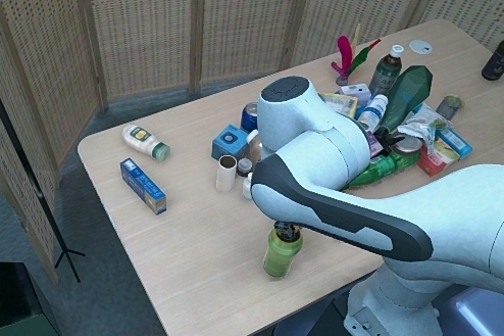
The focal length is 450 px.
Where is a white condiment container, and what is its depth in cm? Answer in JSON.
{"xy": [138, 137], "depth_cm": 122.3}
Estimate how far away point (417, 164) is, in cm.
123.7
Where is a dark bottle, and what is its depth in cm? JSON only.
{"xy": [389, 73], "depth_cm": 122.3}
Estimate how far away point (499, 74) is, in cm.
140.8
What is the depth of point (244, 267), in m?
1.062
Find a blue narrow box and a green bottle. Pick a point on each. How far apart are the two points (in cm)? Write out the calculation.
Blue narrow box: pixel (151, 189), depth ≈ 109.9 cm
Green bottle: pixel (281, 267), depth ≈ 98.0 cm
Difference in the image plane ≈ 34.4 cm
Depth difference = 109.9 − 98.0 = 11.9 cm
Total distance = √(difference in the image plane² + depth difference²) = √(34.4² + 11.9²) = 36.4 cm
